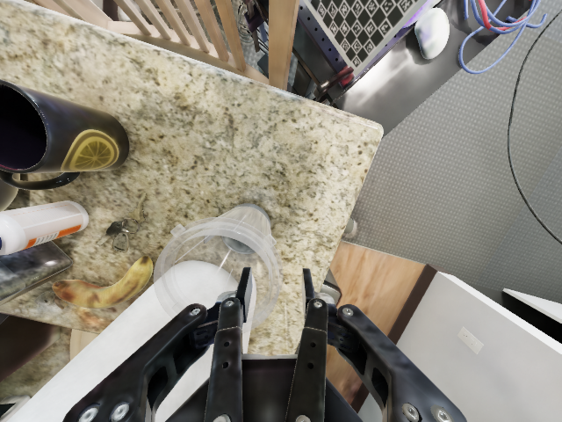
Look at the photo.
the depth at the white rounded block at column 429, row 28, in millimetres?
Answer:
Depth: 399 millimetres.
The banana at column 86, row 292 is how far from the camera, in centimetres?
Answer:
Somewhere near 29.8 centimetres.
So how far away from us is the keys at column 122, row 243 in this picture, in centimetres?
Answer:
Depth: 30.2 centimetres.
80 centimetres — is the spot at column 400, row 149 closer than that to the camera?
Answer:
Nope.
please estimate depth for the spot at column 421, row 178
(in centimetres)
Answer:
The spot at column 421, row 178 sits about 125.7 centimetres away.
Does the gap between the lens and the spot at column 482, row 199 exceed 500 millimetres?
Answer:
Yep.
